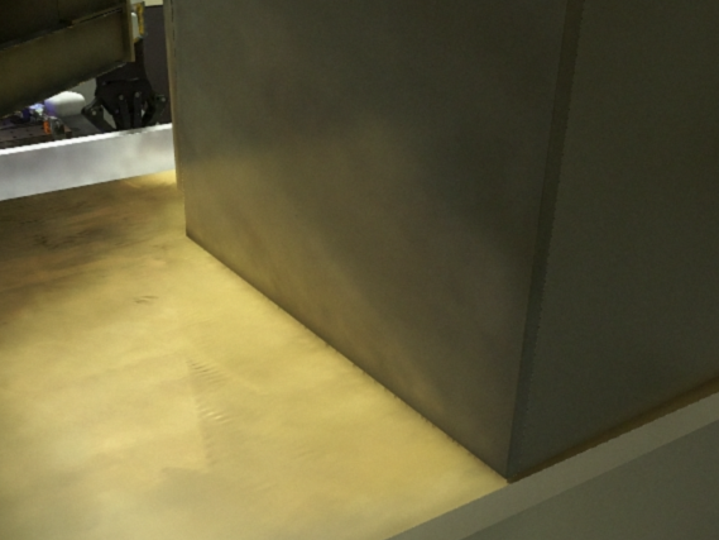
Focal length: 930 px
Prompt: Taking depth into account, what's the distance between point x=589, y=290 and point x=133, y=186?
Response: 62.0 centimetres.

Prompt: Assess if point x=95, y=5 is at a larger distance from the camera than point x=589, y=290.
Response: Yes.

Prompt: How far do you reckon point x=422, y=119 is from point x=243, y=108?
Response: 23.0 centimetres.

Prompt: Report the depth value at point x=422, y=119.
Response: 57.4 centimetres.

